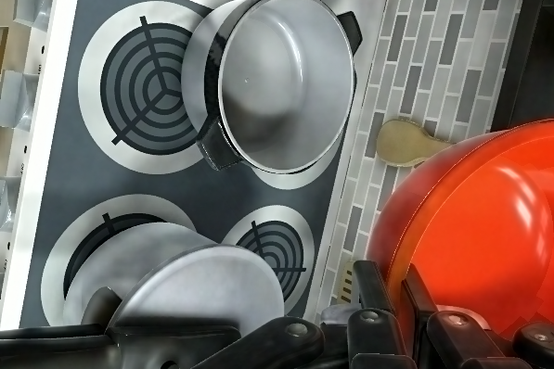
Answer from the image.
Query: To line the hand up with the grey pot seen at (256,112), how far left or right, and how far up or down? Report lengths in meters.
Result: left 0.059 metres; up 0.030 metres
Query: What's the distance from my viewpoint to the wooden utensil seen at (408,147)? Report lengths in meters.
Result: ~0.445 metres
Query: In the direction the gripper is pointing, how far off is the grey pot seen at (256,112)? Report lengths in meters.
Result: ~0.258 metres
